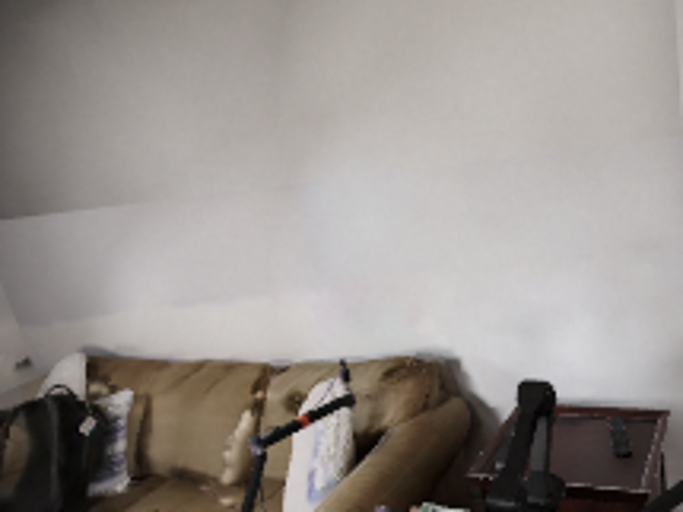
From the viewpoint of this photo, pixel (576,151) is 1.71m away.
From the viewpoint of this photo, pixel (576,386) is 1.90m away.
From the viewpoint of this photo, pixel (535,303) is 1.92m away.
